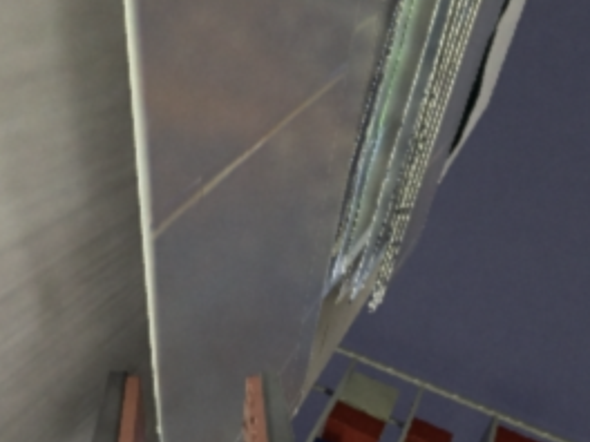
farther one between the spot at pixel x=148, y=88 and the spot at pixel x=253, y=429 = spot at pixel x=253, y=429
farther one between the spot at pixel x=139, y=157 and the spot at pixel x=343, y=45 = spot at pixel x=343, y=45
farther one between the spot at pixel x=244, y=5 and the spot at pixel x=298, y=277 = spot at pixel x=298, y=277
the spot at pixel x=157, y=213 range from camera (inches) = 3.6
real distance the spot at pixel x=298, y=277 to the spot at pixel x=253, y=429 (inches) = 3.4
